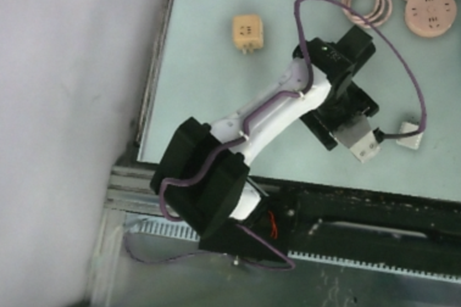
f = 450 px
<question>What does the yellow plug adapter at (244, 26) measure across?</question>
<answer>0.064 meters</answer>
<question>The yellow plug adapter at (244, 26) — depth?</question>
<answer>0.943 meters</answer>
